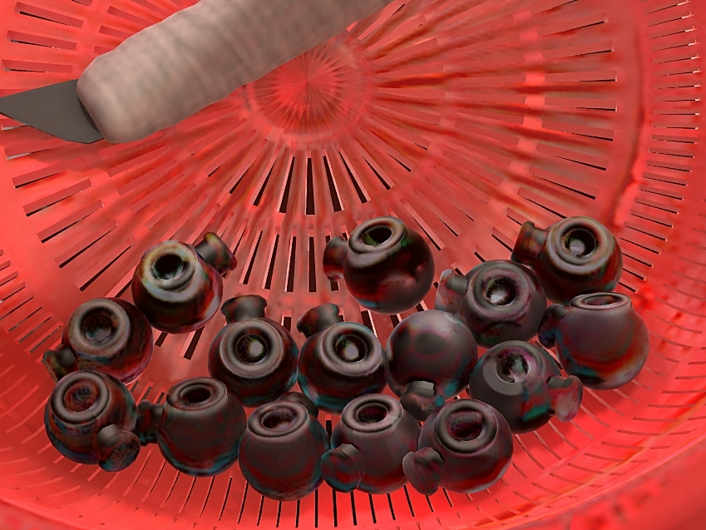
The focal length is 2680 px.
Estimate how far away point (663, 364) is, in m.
0.480
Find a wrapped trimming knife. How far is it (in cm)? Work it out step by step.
Pixel: (218, 32)
Opposite edges: (171, 14), (212, 103)
Apparent size = sqrt((212 - 171)^2 + (103 - 14)^2) = 98 px
Physical size: about 1.8 cm
Distance = focal length * physical size / apparent size = 2680 * 1.8 / 98 = 49.2 cm
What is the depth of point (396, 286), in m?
0.479
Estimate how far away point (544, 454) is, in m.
0.477
